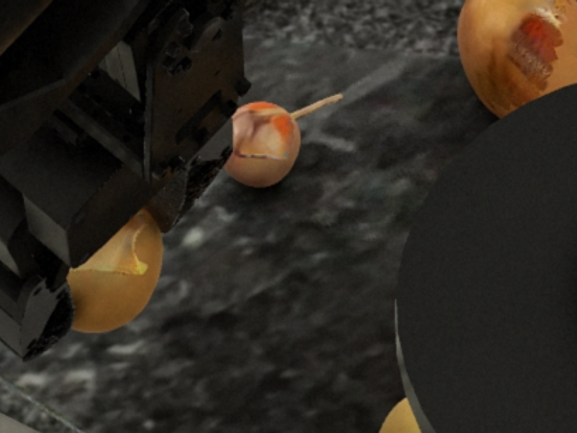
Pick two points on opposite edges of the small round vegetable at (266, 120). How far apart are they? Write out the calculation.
True span ≈ 2.9 cm
Endpoints: (245, 105), (300, 146)
Span in pixels = √((300 − 245)² + (146 − 105)²) = 69 px
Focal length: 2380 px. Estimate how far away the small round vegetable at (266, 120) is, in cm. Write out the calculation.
Distance from the camera = focal length × true span / span in pixels = 2380 × 2.9 / 69 = 100.0 cm
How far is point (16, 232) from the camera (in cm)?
74.5
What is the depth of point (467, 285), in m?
0.546
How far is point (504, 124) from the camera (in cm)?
57.2
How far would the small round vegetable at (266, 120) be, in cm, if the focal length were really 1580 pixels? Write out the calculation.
Distance from the camera = focal length × true span / span in pixels = 1580 × 2.9 / 69 = 66.4 cm
